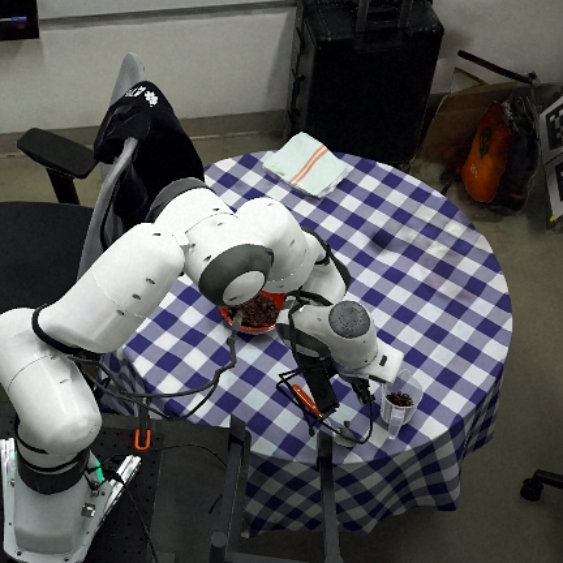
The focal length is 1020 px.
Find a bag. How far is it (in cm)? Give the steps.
Pixel: (502, 168)
Endpoints: (481, 201), (533, 104)
Size in pixels = √((533 − 481)² + (201 − 104)²) = 110 px
True size ≈ 36.6 cm
Depth = focal length × true size ÷ size in pixels = 1020 × 36.6 ÷ 110 = 339.4 cm
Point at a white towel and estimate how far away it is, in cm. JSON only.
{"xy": [312, 168], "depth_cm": 253.5}
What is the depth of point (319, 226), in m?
2.46
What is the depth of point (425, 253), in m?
2.40
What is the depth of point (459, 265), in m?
2.38
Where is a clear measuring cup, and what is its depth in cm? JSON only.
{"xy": [395, 416], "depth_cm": 202.4}
